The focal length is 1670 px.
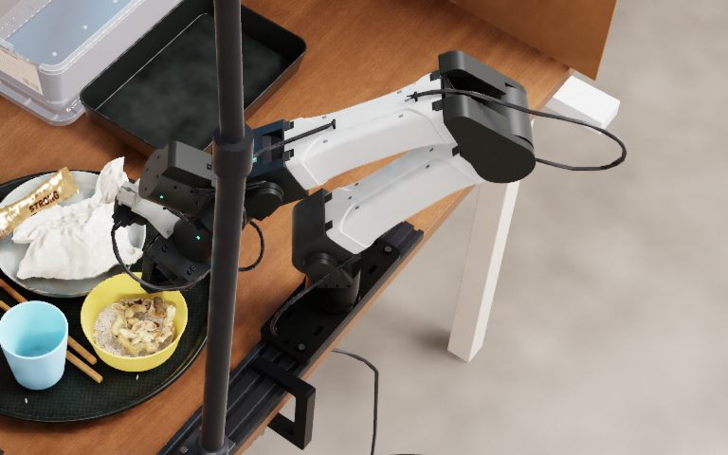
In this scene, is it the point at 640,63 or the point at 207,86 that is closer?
the point at 207,86

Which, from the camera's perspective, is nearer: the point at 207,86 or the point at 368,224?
the point at 368,224

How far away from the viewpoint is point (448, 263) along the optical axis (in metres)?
2.951

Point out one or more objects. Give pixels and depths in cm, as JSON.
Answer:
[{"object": "food waste shells", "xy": [168, 310], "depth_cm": 190.7}, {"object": "blue cup", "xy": [21, 334], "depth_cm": 187.7}, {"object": "white crumpled tissue", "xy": [82, 227], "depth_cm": 196.0}]

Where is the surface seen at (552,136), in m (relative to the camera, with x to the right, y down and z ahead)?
(0.356, -0.173, 3.149)

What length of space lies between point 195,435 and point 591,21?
0.764 meters

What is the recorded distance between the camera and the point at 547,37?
2235mm

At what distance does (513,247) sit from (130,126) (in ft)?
3.406

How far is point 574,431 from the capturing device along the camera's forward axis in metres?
2.758

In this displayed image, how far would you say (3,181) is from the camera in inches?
81.20

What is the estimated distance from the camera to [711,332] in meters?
2.900

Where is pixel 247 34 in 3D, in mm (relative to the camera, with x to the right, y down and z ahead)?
(-156, -259, 2235)

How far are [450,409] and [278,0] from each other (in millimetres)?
823

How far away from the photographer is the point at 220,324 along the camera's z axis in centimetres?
159.4

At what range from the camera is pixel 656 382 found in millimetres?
2828

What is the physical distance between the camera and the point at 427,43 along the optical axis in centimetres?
225.7

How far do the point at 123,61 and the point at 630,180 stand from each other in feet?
4.094

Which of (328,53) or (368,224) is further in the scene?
(328,53)
